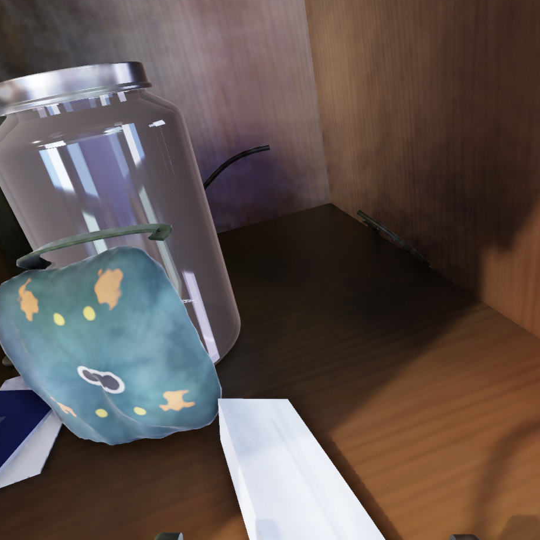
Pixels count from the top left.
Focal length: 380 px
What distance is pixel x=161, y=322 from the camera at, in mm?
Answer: It's roughly 153 mm from the lens.
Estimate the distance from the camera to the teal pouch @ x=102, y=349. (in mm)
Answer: Close to 155 mm.
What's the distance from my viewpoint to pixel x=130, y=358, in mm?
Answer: I'd estimate 155 mm.
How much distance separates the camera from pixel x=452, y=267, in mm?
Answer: It's 254 mm away.
